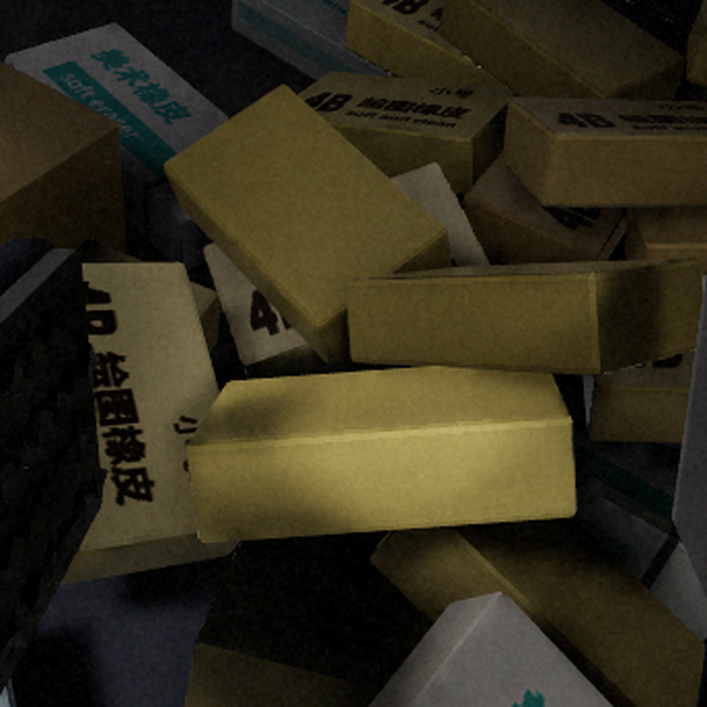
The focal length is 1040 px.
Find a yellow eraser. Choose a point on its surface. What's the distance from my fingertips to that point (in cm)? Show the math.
Where the fingertips would meet: pixel (392, 388), depth ≈ 9.3 cm
Yellow eraser: pixel (449, 447), depth ≈ 9.8 cm
Forward = object depth − fingertip depth = 9.8 − 9.3 = 0.5 cm
Right of the fingertips ≈ 0.5 cm
Down from the fingertips ≈ 0.6 cm
Straight-line distance = √(forward² + right² + down²) = √(0.5² + 0.5² + 0.6²) = 0.9 cm
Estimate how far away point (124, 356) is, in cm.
12.3
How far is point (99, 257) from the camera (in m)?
0.148
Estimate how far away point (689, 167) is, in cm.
14.5
